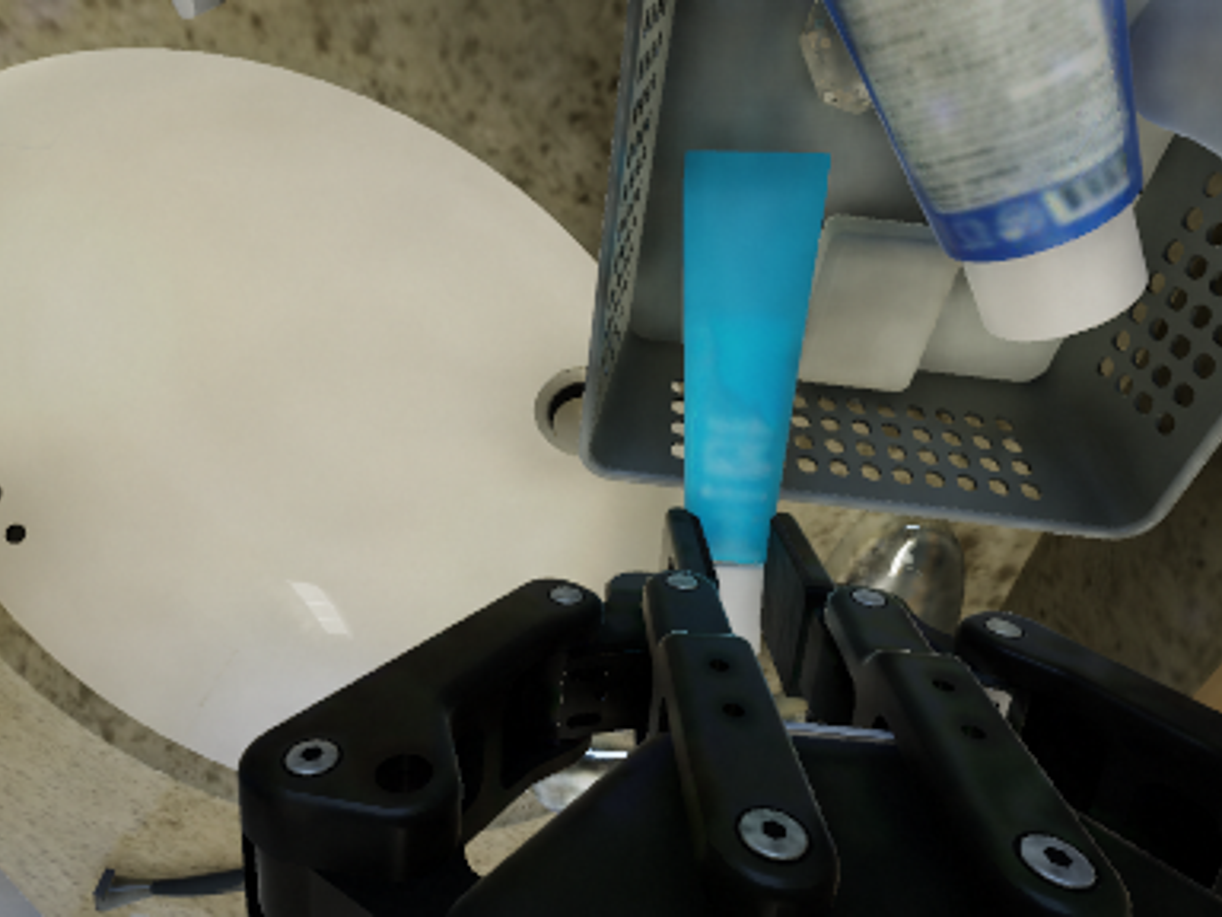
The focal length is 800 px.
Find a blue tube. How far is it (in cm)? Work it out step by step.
Position in the image: (749, 297)
Edges: (757, 152), (757, 563)
Apparent size = 563 - 152 = 411 px
Actual size ~ 8.5 cm
Distance from the camera = focal length * actual size / apparent size = 800 * 8.5 / 411 = 16.5 cm
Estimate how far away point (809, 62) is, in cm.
19.2
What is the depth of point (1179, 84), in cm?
15.8
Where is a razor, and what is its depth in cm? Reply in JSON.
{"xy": [112, 899], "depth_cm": 52.6}
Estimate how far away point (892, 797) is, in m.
0.086
